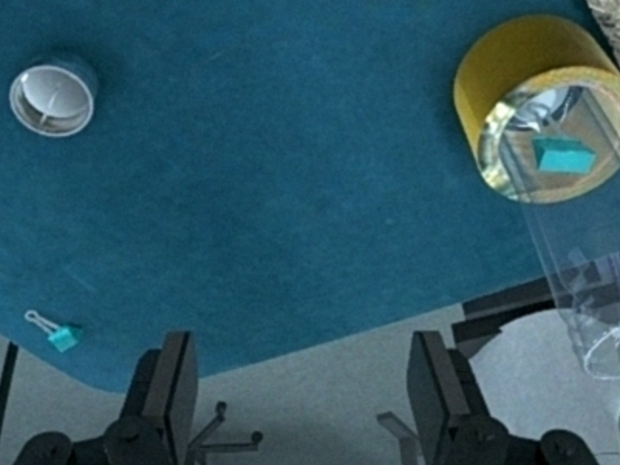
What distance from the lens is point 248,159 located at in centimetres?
37.8

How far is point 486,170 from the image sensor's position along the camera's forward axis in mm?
317

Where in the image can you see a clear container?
(579, 206)

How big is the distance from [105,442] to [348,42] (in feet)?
0.86

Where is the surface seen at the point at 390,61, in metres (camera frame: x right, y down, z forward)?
(0.047, -0.100, 0.326)

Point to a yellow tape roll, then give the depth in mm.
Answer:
[537, 47], 281 mm

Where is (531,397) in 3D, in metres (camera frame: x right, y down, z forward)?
(0.200, 0.144, 0.478)

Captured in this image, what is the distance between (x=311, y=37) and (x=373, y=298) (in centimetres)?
26.1

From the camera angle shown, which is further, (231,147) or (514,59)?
(231,147)

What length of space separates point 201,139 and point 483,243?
23.6cm

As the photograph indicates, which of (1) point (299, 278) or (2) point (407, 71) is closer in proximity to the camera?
(2) point (407, 71)

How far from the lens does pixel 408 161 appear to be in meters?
0.39

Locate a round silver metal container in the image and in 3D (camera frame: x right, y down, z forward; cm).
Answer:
[56,95], at (-14.9, -8.5, 31.7)

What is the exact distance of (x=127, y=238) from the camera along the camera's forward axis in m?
0.43

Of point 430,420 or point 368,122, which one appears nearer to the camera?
point 430,420

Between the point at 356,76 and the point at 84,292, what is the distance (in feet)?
0.99

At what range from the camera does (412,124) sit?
36.2 centimetres

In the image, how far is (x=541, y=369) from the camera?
0.48 metres

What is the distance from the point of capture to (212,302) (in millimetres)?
496

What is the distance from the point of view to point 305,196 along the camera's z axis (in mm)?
407
